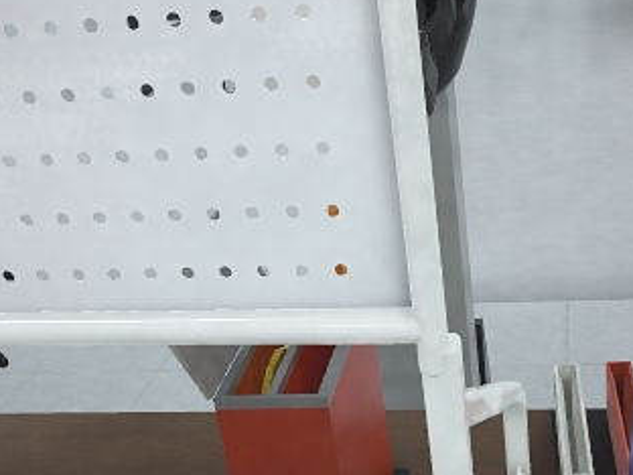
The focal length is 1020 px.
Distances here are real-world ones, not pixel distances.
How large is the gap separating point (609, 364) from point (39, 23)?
2.068 ft

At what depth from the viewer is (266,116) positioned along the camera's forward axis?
1.283 ft

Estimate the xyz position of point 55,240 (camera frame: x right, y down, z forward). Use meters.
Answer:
(-0.108, 0.002, 0.438)

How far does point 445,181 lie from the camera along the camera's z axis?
1330 mm

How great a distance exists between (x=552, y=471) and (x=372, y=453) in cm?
17.0

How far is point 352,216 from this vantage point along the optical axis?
0.40 m

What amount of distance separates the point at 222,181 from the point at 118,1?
76 millimetres

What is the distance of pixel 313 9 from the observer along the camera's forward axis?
0.37m

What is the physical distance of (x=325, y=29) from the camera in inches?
14.61

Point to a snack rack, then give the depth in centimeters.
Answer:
[366, 303], 41.4 centimeters

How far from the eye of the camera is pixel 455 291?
1390mm

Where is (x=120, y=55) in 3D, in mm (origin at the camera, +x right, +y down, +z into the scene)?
(-72, -67, 396)

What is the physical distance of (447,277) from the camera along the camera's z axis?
54.50 inches

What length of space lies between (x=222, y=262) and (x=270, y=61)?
3.46 inches

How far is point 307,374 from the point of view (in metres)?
0.74
